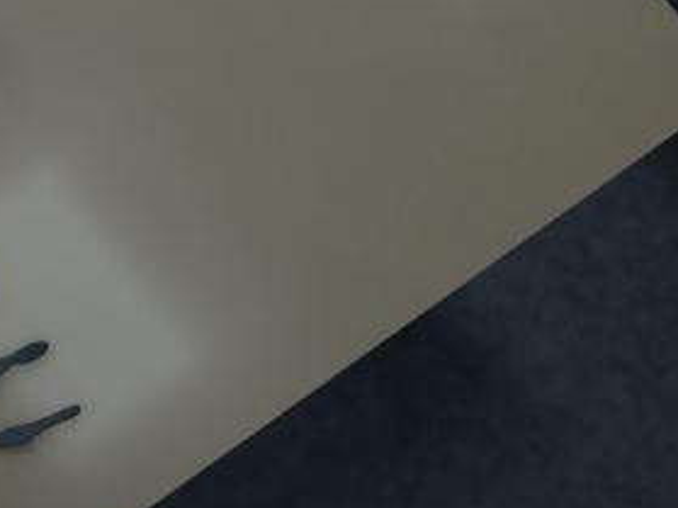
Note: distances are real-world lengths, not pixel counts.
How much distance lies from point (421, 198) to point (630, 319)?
111.8cm

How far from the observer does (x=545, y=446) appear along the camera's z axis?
78.19 inches

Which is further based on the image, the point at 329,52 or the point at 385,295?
the point at 329,52

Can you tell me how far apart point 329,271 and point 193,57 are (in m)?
0.25

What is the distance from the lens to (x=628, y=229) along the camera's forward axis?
2.25 m

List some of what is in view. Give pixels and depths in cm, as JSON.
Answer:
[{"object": "grey utensil", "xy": [37, 351], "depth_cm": 93.0}]

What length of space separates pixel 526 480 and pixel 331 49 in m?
1.01

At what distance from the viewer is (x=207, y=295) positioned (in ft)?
3.35

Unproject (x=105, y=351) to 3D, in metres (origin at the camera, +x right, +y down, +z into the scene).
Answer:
(-0.203, 0.085, 0.962)

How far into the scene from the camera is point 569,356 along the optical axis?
2080 mm

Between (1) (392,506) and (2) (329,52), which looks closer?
(2) (329,52)

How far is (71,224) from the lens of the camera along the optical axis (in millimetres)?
997

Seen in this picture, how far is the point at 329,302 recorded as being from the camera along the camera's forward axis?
1069 millimetres

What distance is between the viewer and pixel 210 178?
1.07 metres

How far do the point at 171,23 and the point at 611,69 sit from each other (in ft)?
1.68

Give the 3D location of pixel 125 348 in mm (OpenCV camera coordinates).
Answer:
(-188, 83, 970)

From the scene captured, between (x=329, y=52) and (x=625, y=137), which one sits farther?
(x=625, y=137)

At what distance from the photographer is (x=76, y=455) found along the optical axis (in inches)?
36.05
